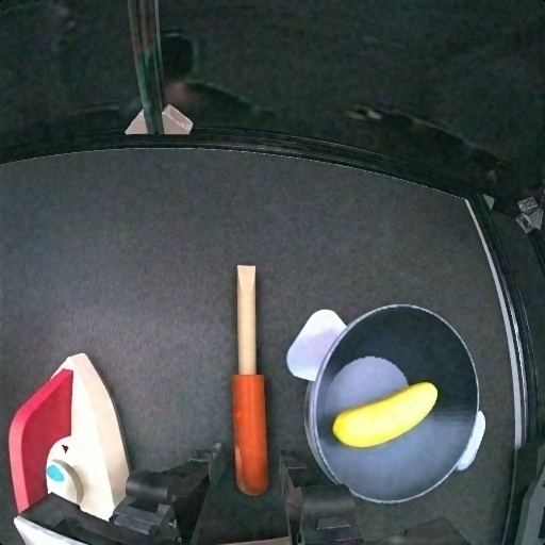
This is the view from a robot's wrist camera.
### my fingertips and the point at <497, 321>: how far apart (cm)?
The fingertips are 28.1 cm from the point at <497, 321>.

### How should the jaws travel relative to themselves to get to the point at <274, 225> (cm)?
The fingertips need to go 1.4 cm right, 16.8 cm up and 6.3 cm forward.

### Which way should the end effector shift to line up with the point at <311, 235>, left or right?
I'd say right.

